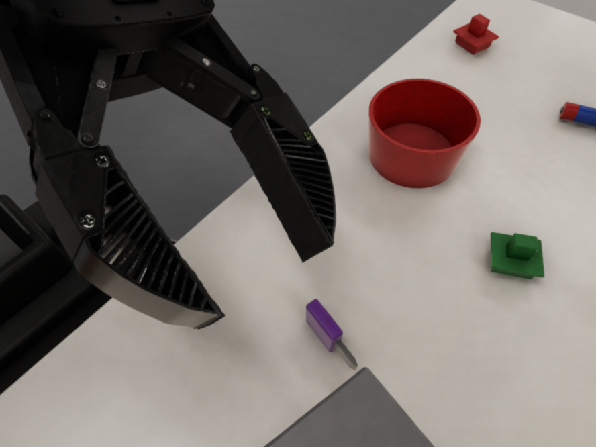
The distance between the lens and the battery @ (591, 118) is three hundred seventy-three millimetres.
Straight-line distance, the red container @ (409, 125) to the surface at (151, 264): two hundred seventy-three millimetres.
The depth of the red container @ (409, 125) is three hundred eighty-one millimetres.
